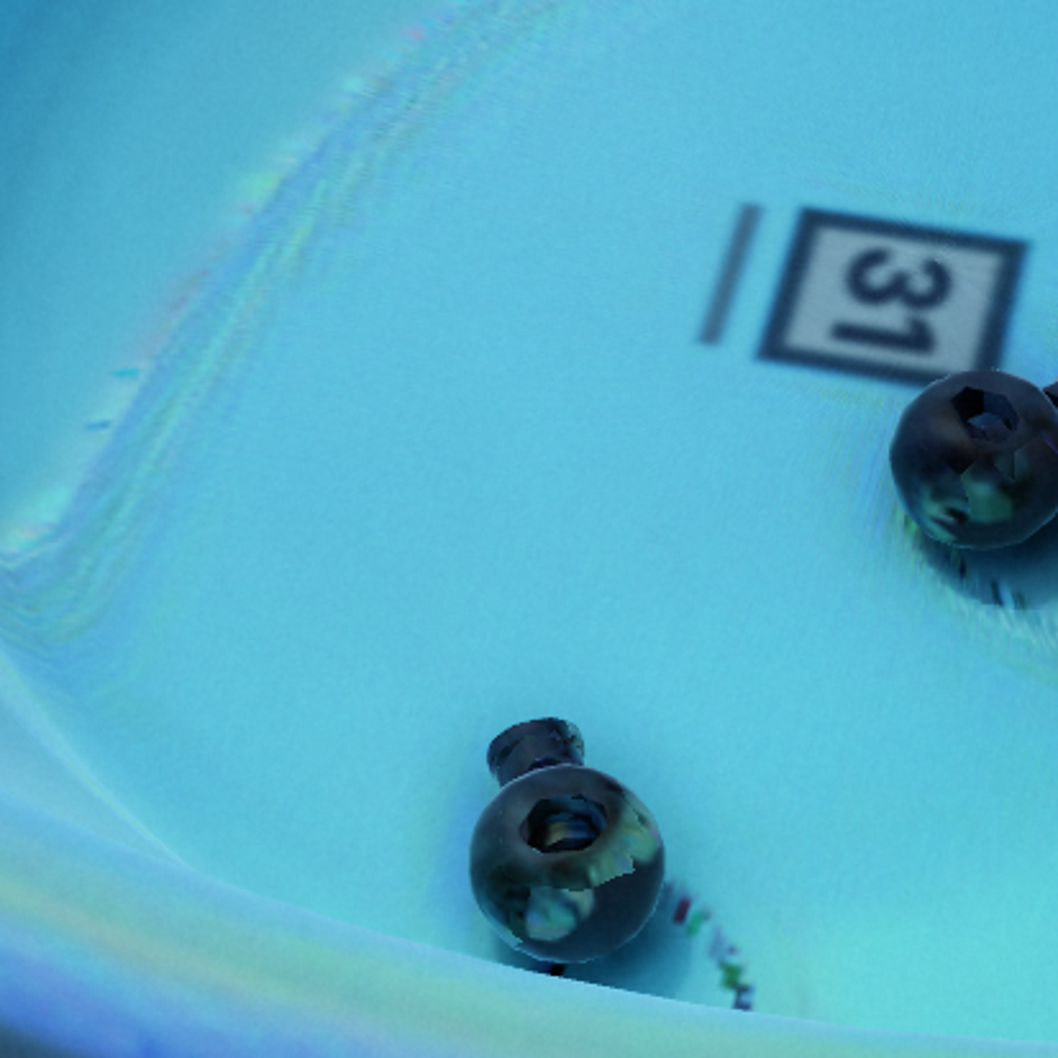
### With the gripper opened to 0.034 m, will the black hollow ball at pixel x=541, y=774 fit between the fingers?
Yes

### the depth at the black hollow ball at pixel x=541, y=774?
About 0.253 m

